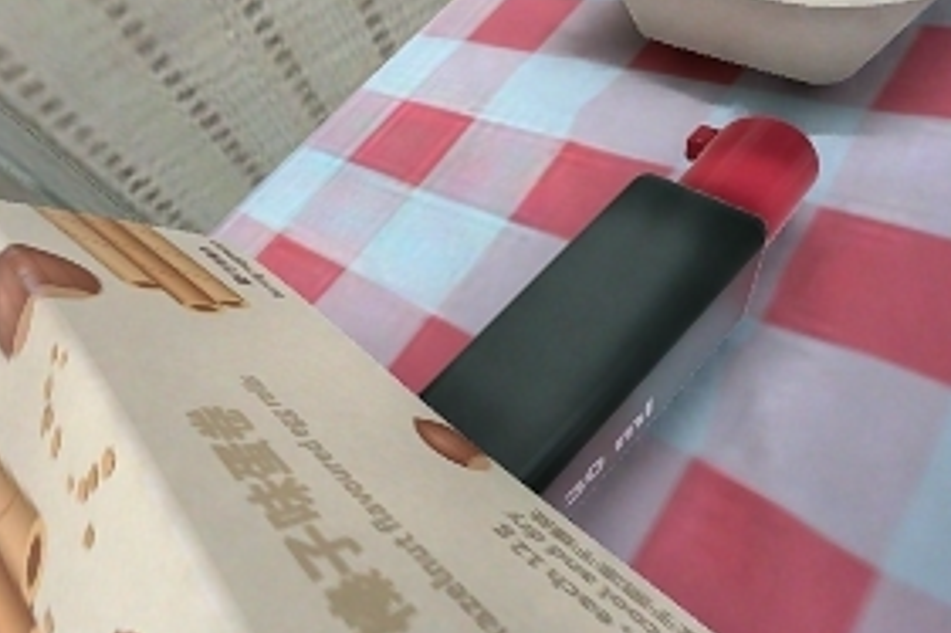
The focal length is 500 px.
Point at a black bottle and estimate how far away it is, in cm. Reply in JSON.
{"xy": [536, 404], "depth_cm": 9.2}
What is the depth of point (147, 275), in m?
0.093
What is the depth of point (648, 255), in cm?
10.2
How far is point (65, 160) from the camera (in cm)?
32.9
